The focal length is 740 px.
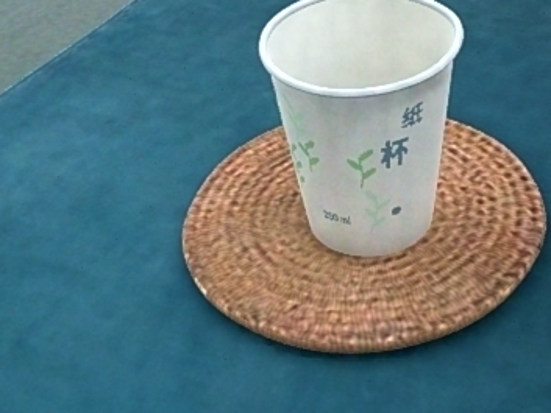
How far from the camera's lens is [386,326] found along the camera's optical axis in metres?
0.27

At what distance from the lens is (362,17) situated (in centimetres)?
29.9

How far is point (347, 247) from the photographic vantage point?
0.30 meters

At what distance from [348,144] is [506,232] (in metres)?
0.09

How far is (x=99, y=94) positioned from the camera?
0.44 metres

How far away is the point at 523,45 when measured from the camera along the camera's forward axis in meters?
0.42

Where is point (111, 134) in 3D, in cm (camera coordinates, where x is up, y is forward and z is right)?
(3.7, 40.9, -8.7)

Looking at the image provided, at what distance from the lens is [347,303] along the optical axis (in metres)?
0.28

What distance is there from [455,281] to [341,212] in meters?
0.05

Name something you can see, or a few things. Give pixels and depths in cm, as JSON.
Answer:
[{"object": "brown rattan coaster", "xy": [419, 292], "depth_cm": 28.1}, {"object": "white paper cup", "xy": [372, 180], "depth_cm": 26.9}]

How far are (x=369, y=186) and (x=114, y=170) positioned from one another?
0.16m

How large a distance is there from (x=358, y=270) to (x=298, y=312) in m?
0.03

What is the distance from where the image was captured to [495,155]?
0.34 meters

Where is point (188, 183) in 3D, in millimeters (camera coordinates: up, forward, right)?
(11, 367, -42)

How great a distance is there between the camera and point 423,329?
267 mm

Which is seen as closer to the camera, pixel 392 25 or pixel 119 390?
pixel 119 390
